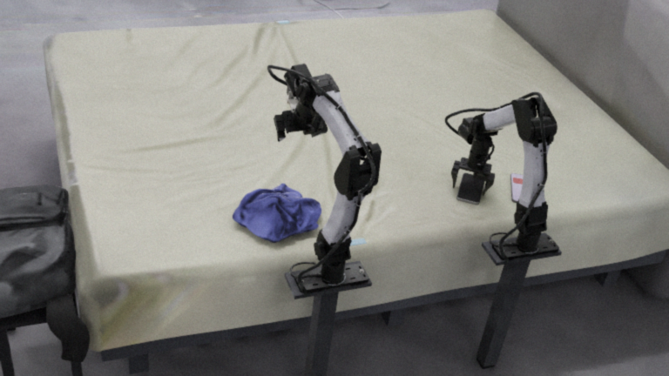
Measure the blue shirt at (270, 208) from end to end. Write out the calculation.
Real size: about 22.1 cm
Opposite edges: (244, 195), (310, 230)
Size in the image = sqrt((310 - 244)^2 + (230 - 195)^2) = 75 px
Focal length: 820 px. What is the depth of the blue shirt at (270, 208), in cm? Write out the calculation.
Distance = focal length * real size / size in the image = 820 * 22.1 / 75 = 241.6 cm
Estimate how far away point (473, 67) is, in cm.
342.9
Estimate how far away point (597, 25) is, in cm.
317.9
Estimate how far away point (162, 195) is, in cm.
250.5
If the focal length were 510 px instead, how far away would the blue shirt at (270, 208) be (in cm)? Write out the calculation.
Distance = focal length * real size / size in the image = 510 * 22.1 / 75 = 150.3 cm
